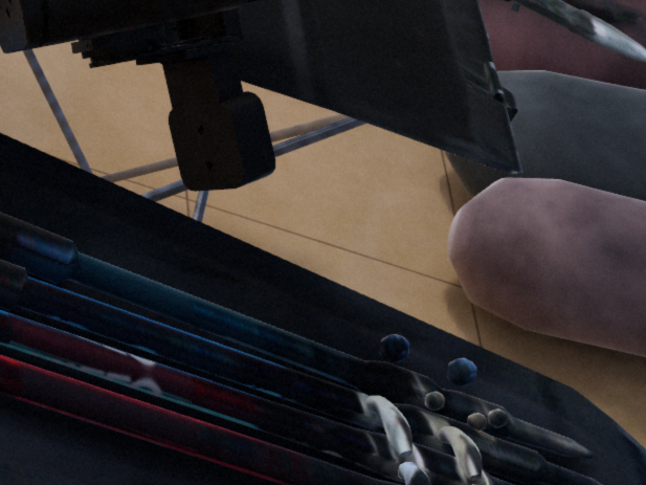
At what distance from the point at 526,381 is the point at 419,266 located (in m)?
0.886

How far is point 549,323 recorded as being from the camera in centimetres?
269.4

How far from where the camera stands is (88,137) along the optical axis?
8.742 feet

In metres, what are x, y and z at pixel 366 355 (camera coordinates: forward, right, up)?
(1.816, 0.028, -0.073)

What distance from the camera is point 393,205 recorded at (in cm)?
282.0

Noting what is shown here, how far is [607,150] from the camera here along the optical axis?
9.233 feet

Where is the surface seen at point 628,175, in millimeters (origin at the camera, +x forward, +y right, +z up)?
(2820, 308, 67)

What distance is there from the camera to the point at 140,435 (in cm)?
163.1

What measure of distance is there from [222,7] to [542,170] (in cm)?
143.3

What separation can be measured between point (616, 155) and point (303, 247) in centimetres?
35.0

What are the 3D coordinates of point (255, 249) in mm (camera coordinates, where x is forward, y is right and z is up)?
(1848, -44, -5)

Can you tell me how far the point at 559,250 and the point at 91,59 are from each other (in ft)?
4.058

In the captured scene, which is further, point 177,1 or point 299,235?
point 299,235

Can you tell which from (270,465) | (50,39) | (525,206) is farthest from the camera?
(525,206)

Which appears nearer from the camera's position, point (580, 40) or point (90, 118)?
point (90, 118)

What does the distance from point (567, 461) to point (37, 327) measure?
15.33 inches

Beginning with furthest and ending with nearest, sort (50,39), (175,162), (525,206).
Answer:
(525,206), (175,162), (50,39)

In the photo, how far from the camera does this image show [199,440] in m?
1.638

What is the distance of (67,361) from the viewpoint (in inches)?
64.87

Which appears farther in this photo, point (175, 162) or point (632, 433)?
point (632, 433)

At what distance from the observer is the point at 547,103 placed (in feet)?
9.224

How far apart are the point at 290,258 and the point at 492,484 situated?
0.949m

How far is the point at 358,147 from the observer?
113.10 inches
